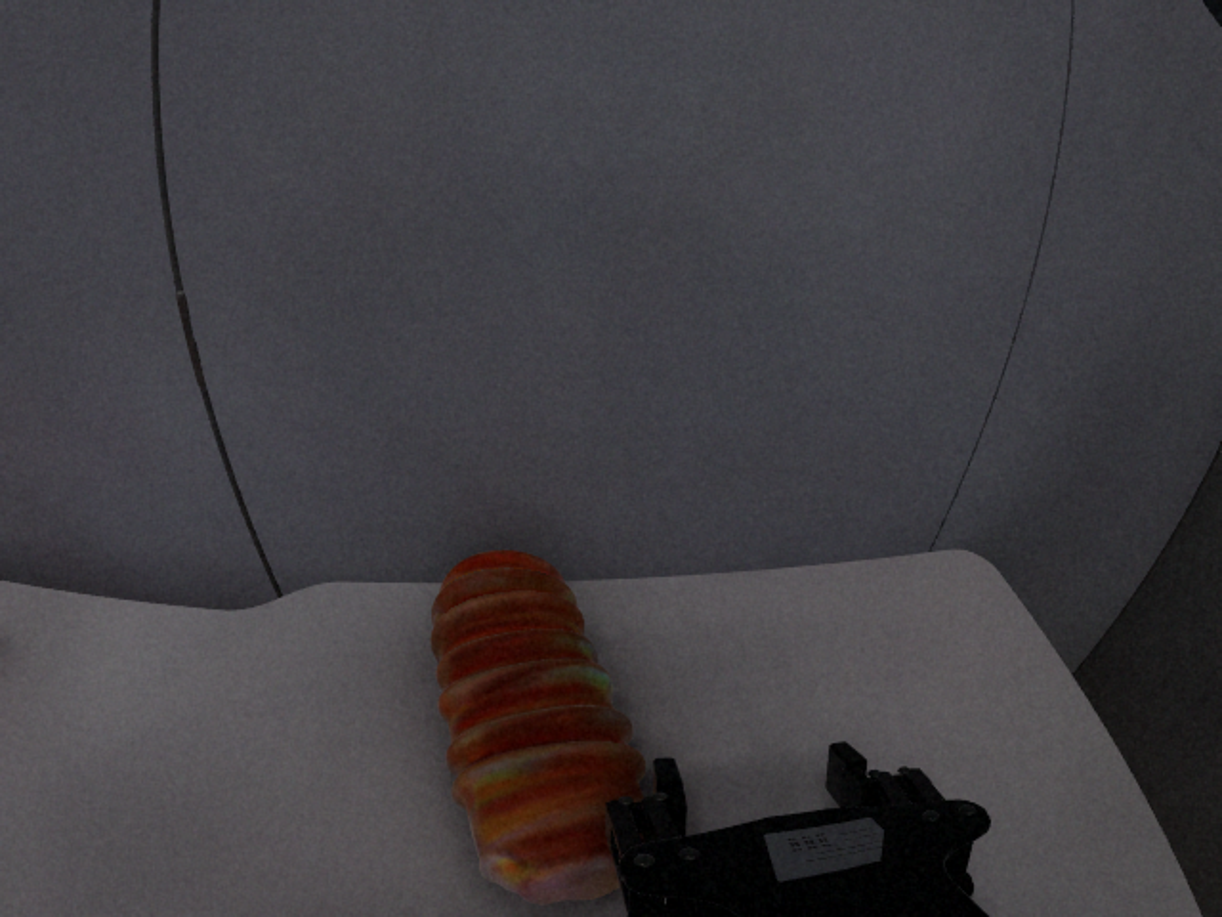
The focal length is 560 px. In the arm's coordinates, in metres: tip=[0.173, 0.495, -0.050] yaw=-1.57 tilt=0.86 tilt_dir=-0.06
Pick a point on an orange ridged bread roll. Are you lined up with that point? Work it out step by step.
Orange ridged bread roll: pixel (514, 690)
Where the gripper would land if it went straight down: (733, 809)
Offset right in the image ≈ -0.083 m
Offset up in the image ≈ 0.028 m
Image right, in the arm's axes = (cos(yaw), sin(yaw)) = (cos(-1.57), sin(-1.57)) = (0.001, -1.000)
Image up, in the arm's axes = (-sin(yaw), cos(yaw)) = (1.000, 0.001)
Move = offset right × image right + offset up × image up = -0.083 × (0.001, -1.000) + 0.028 × (1.000, 0.001) = (0.028, 0.083) m
New position = tip + move = (0.173, 0.495) + (0.028, 0.083) = (0.201, 0.578) m
Distance to move = √(0.028² + 0.083²) = 0.088 m
Lined up (within 0.02 m)? 0.088 ≥ 0.02, so no
